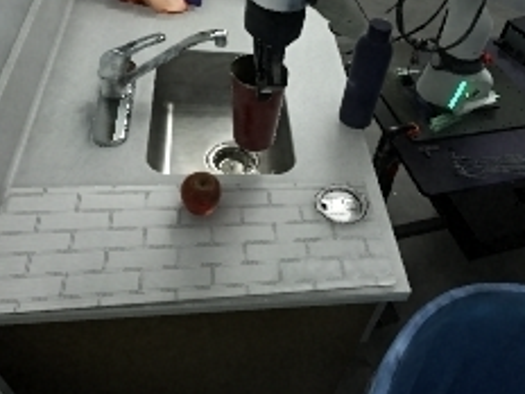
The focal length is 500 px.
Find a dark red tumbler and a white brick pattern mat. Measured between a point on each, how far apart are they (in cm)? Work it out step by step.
Dark red tumbler: at (259, 121), depth ~ 77.5 cm
White brick pattern mat: at (123, 238), depth ~ 74.2 cm
Offset in the image plane ~ 26.8 cm
Depth offset = 77.5 - 74.2 = 3.3 cm
Distance = sqrt(offset in the image plane**2 + depth offset**2) = sqrt(26.8**2 + 3.3**2) = 27.0 cm
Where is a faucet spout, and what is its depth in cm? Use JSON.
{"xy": [148, 66], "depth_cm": 90.5}
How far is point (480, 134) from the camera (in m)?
1.310
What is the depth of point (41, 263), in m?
0.691
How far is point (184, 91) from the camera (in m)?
1.190
